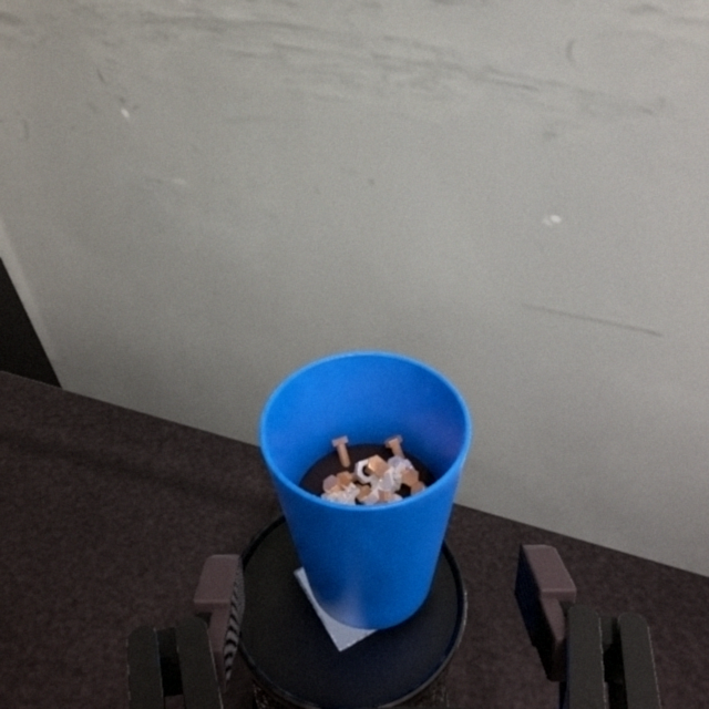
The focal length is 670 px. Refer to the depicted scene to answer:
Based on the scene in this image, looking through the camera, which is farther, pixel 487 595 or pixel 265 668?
pixel 487 595

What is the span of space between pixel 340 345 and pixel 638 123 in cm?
36.4

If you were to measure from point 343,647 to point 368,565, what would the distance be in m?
0.052

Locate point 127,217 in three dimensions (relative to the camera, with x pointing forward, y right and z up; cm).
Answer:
(72.0, -24.5, 14.8)

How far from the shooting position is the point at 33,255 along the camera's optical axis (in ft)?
2.703

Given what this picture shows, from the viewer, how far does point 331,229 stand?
0.627 m

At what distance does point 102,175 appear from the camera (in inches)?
27.36

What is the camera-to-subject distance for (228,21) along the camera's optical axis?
0.536 metres

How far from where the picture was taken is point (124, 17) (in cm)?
56.8

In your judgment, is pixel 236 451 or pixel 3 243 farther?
pixel 3 243

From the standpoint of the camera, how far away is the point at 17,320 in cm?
89.1

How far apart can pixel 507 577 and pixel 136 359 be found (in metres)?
0.656

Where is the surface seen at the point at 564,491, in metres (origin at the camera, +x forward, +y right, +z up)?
(0.732, 0.231, -0.150)

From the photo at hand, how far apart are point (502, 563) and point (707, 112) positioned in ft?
1.083

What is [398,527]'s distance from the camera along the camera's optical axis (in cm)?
17.8

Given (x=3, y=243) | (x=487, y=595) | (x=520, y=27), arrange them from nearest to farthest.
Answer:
(x=487, y=595)
(x=520, y=27)
(x=3, y=243)

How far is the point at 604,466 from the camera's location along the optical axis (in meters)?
0.687
